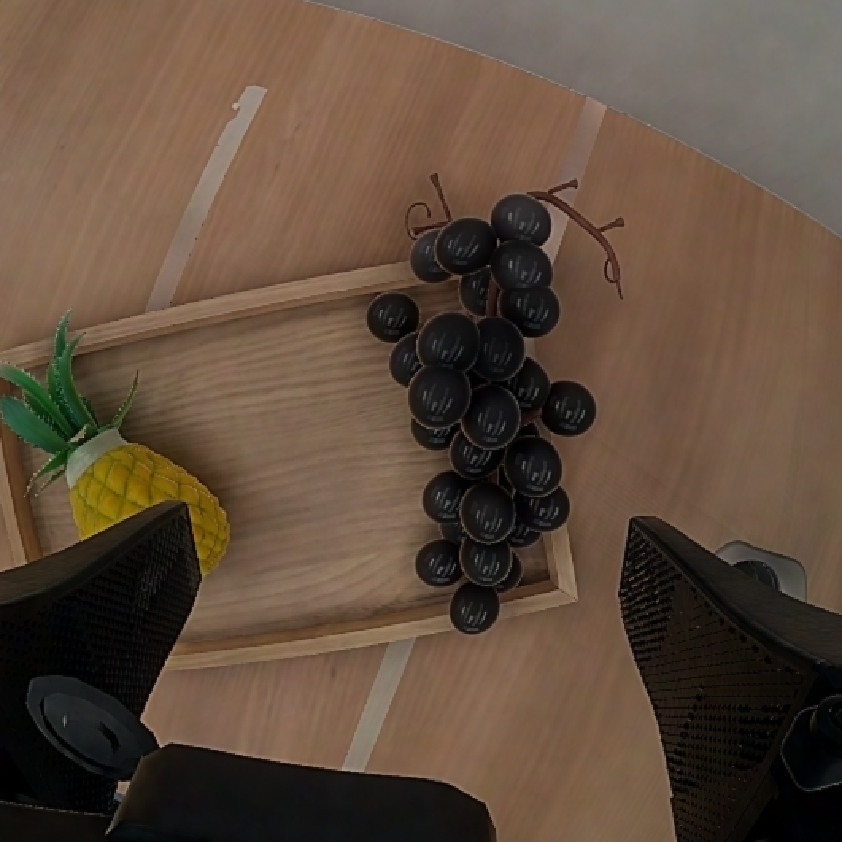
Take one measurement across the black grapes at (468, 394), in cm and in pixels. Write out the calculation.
True size ≈ 7.5 cm
Endpoints: (392, 377), (593, 422)
Apparent size = √((593 − 392)² + (422 − 377)²) = 206 px
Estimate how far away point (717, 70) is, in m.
0.214
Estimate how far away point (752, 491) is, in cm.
28.9
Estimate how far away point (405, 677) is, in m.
0.271
